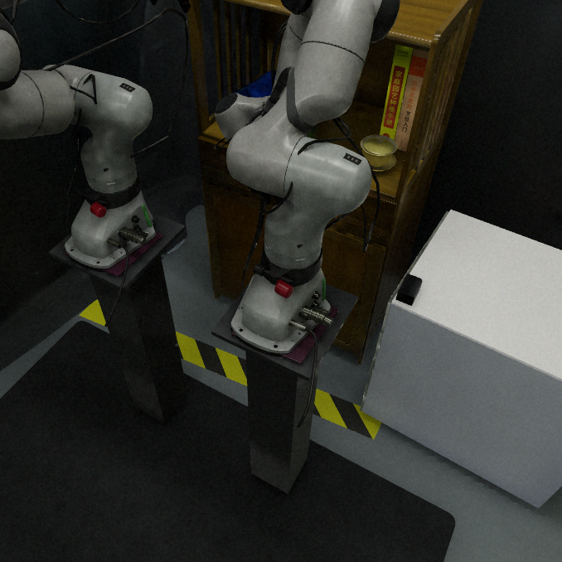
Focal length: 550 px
Of point (140, 530) and point (272, 415), which has the smaller depth?
1: point (140, 530) 2: point (272, 415)
2: point (272, 415)
Which is at a greater distance from the camera, point (239, 363) or the yellow book seen at (399, 88)?
1: the yellow book seen at (399, 88) 2: point (239, 363)
2: point (239, 363)
Taking 3 ft as the threshold, is point (210, 143) beyond it from the camera?
1: Yes 2: No
1: Yes
Please report the distance between the lens and point (228, 515).
1: 10 ft 2: 3 ft 3: 2 ft 4: 5 ft
4: 5 ft
Estimate depth: point (84, 478).
1: 6 ft 2: 8 ft
1: 6 ft
How much distance separates the camera from point (481, 508)?
1: 6 ft 2: 11 ft
1: 6 ft
